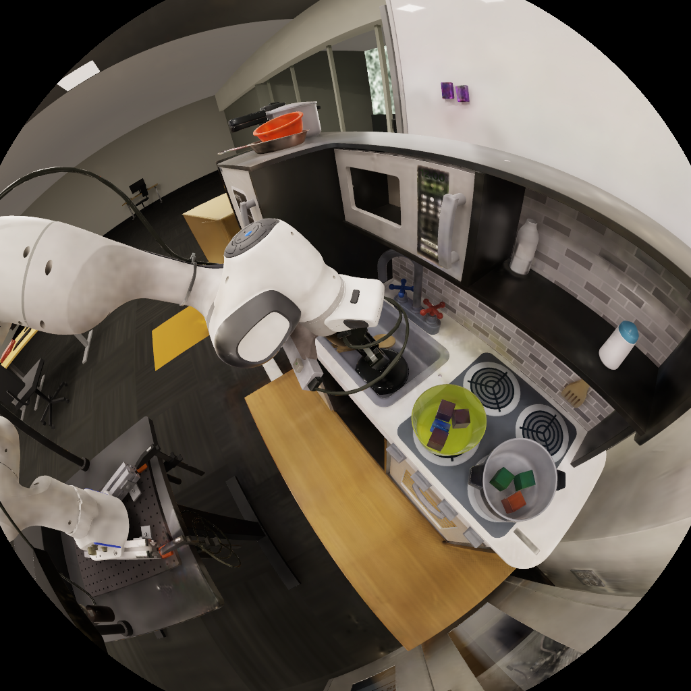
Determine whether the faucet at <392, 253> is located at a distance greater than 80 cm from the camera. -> no
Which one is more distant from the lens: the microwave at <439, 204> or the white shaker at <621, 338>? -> microwave
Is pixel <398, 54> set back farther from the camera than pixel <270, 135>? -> yes
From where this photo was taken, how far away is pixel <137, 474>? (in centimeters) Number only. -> 49.7
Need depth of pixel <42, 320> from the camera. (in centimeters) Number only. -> 12.8
